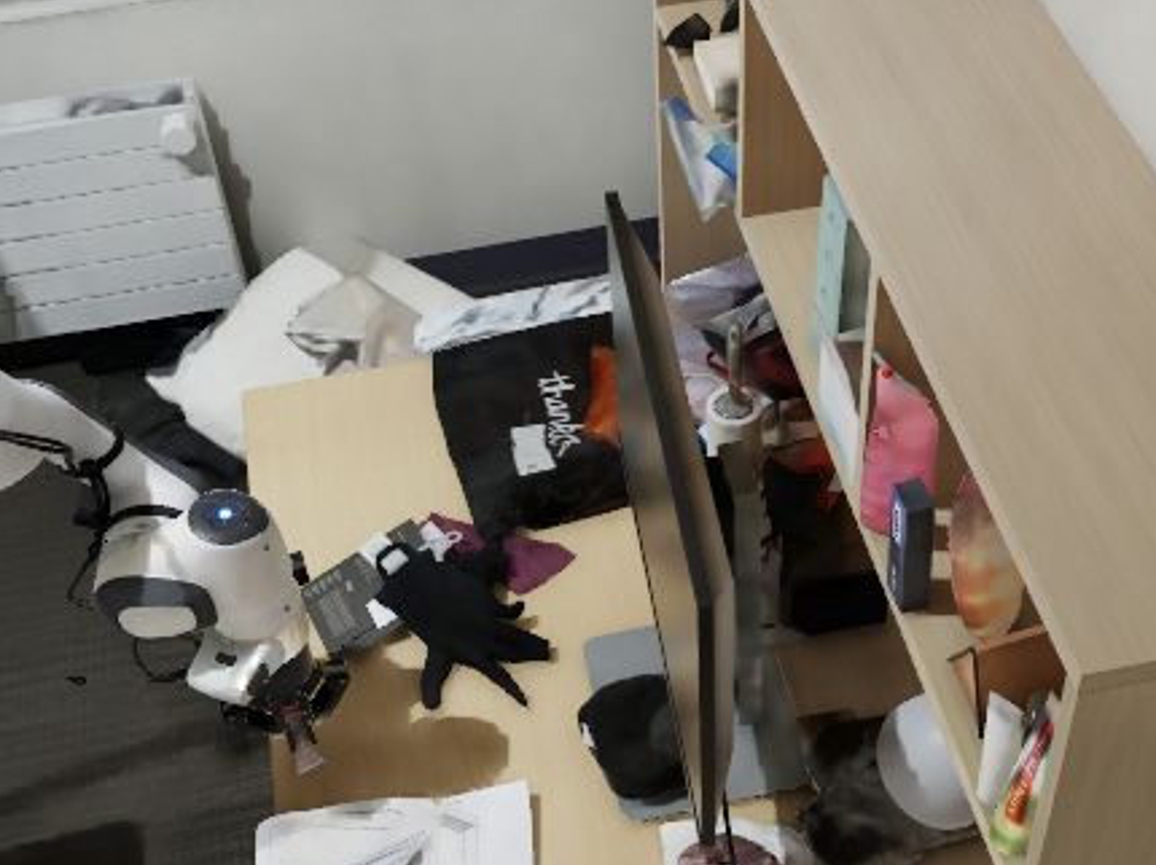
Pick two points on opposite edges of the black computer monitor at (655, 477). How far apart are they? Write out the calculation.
Physical size ≈ 61.2 cm
Endpoints: (607, 193), (714, 827)
Size in the image = √((714 − 607)² + (827 − 193)²) = 643 px
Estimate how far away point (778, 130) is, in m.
1.716
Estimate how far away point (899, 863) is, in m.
1.798
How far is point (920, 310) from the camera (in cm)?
126.6
